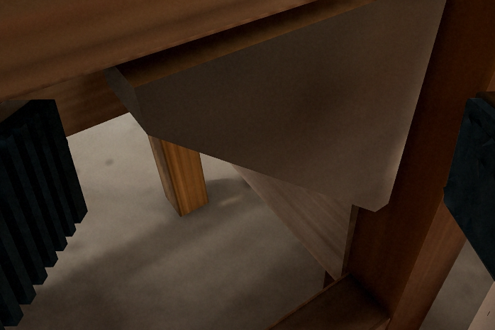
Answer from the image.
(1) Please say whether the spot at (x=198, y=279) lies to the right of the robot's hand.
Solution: nope
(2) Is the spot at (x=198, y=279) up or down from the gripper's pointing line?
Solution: Move the gripper down.
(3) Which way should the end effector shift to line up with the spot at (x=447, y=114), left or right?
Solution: For the spot at (x=447, y=114), it's right.
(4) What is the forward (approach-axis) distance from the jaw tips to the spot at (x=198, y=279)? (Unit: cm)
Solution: That'd be 27 cm.
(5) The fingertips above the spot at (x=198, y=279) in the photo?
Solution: Yep.
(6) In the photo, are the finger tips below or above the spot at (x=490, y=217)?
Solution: In the photo, the finger tips are above the spot at (x=490, y=217).
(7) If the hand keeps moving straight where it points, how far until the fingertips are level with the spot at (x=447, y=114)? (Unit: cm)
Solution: 4 cm ahead.
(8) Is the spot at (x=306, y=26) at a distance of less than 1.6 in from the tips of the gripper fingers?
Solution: yep
